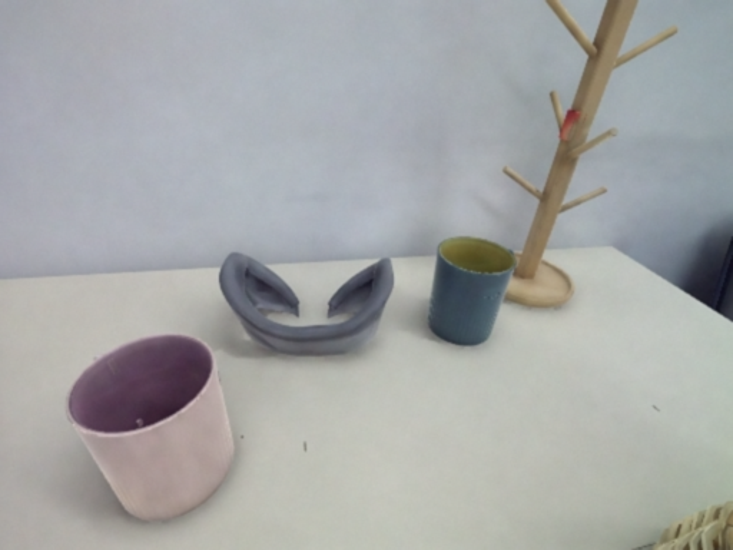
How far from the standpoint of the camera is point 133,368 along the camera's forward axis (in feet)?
0.83

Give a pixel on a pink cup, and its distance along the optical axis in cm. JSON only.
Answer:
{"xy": [148, 447], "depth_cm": 19.9}

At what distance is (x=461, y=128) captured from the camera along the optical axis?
469mm

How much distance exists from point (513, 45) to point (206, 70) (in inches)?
13.70

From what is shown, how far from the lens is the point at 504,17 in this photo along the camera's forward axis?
0.41 meters

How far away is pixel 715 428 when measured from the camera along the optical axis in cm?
32.8

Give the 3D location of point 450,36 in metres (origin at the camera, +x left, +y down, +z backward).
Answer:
(-0.094, -0.269, -0.410)

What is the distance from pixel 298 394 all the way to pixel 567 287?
38.6 centimetres

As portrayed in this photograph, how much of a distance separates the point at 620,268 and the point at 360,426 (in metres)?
0.50

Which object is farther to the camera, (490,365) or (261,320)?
(490,365)

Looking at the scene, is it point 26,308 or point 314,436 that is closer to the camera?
point 314,436

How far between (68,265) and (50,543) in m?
0.35

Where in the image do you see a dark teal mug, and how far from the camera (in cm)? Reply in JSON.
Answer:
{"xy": [478, 287], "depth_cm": 35.5}

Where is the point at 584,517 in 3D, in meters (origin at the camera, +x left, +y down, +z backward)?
(-0.155, 0.172, -0.258)

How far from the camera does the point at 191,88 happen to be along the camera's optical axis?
386 millimetres

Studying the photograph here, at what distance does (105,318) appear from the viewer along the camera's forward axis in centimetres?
40.3

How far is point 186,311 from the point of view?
42.2 cm

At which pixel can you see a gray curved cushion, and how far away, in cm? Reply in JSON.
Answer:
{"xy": [236, 275], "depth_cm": 35.3}

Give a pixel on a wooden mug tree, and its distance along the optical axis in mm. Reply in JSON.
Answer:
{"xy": [553, 287], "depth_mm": 495}

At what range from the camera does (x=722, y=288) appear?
619 mm

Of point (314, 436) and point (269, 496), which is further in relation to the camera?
point (314, 436)
